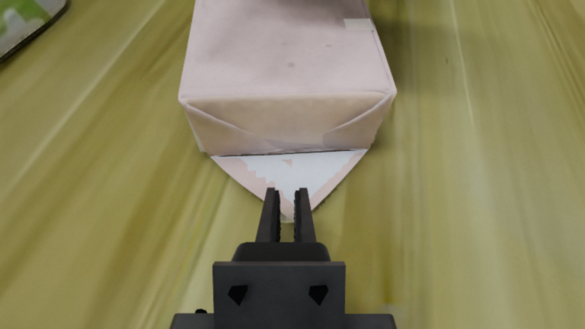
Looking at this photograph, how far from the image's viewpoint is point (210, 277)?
17.9cm

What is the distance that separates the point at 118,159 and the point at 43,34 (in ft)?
0.61

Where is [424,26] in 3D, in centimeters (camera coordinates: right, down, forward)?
(13.6, -14.2, 32.3)

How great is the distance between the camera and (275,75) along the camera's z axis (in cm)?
18.1

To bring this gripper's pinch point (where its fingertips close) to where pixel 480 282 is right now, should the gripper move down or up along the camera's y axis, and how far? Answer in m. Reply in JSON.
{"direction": "down", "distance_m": 0.045}

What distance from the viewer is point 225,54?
191mm

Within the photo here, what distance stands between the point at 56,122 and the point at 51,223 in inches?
3.51

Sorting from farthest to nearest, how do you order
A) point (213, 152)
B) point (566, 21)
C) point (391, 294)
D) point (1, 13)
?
point (566, 21) → point (1, 13) → point (213, 152) → point (391, 294)

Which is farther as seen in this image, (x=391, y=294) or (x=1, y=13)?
(x=1, y=13)

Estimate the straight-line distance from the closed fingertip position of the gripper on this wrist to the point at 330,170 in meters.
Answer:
0.06

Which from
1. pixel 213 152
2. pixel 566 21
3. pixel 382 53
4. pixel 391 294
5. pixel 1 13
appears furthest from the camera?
pixel 566 21

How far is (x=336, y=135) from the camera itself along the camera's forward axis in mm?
210

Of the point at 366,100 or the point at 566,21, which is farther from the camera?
the point at 566,21

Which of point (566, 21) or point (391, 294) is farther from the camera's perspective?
point (566, 21)

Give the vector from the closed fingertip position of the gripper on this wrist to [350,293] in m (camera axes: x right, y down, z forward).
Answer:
(0.035, 0.049, 0.009)

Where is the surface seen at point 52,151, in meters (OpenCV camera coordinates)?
(-0.173, -0.009, 0.226)

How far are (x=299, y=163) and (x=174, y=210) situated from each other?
0.09 m

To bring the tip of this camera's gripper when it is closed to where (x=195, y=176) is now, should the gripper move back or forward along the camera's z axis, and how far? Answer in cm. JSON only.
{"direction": "forward", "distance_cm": 5.0}

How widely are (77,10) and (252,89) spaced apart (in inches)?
10.99

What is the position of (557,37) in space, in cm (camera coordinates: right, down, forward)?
(26.7, -12.8, 31.6)

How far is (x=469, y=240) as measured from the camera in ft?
0.64

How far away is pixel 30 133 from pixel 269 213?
21.3 cm

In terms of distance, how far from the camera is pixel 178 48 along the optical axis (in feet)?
0.97

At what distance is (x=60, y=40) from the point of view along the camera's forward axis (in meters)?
0.30

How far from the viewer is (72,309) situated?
169 mm

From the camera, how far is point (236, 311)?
0.212ft

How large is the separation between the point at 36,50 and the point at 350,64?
0.29 m
